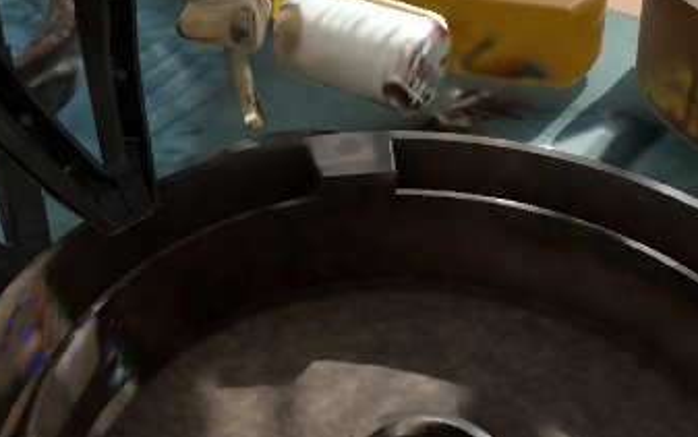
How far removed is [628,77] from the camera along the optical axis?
46.8 centimetres

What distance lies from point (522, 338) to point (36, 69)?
18.5 cm

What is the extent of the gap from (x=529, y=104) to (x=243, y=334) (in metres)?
0.159

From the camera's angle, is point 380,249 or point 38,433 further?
point 380,249

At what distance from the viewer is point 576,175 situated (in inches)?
13.21

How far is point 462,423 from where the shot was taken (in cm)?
29.2

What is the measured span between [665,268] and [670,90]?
126mm

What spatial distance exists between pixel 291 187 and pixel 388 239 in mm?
27

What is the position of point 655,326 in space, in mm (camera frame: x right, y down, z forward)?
(69, 24, 326)

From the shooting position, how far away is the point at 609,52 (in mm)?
481

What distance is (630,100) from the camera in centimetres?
45.7

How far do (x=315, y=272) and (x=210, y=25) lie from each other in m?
0.108

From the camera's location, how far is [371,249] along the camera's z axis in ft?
1.127

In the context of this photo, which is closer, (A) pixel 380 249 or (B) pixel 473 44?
(A) pixel 380 249

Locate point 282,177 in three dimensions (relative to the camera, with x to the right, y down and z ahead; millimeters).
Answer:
(-16, -10, 341)

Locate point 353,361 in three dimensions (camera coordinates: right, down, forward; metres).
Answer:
(0.001, 0.033, 0.330)

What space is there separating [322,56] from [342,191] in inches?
4.46

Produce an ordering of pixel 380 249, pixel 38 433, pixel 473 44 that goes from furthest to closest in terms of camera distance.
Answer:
1. pixel 473 44
2. pixel 380 249
3. pixel 38 433

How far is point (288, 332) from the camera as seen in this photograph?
1.103 ft

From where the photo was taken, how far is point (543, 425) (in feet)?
1.034

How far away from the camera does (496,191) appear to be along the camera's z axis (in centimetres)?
34.6

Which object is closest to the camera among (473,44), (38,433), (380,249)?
(38,433)
